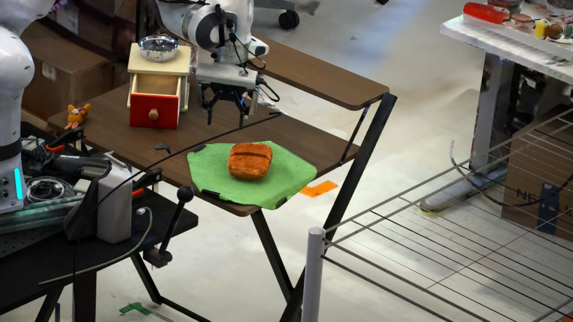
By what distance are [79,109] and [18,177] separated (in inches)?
23.66

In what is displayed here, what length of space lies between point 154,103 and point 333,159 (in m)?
0.448

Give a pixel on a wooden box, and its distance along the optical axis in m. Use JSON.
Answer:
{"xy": [149, 106], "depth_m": 4.587}

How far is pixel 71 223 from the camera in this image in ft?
13.253

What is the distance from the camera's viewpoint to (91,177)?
167.06 inches

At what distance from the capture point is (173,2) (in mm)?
4229

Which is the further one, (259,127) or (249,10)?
(259,127)

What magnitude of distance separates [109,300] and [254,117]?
0.840m

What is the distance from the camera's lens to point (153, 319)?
5183 mm

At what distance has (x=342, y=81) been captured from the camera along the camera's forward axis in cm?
462.4

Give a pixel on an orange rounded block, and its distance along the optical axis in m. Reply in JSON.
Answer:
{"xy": [242, 166], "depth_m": 4.385}

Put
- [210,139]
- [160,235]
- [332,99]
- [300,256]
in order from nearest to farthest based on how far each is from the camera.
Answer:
[210,139]
[160,235]
[332,99]
[300,256]

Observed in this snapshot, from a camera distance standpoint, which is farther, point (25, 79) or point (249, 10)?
point (249, 10)

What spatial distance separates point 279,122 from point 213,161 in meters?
0.274

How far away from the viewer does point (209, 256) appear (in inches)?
216.58

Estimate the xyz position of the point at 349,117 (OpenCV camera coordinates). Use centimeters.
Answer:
(20.8, -14.5, 636.5)

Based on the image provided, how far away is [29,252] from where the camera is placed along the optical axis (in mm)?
4016

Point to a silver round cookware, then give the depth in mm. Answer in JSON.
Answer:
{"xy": [146, 42], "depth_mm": 4716}

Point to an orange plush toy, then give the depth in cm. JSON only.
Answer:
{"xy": [75, 118], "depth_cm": 458.7}

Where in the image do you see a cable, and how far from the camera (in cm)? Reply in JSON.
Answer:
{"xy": [147, 231], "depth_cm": 410.3}

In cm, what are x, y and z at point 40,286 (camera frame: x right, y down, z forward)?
(-50.0, 25.5, 390.1)

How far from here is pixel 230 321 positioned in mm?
5201
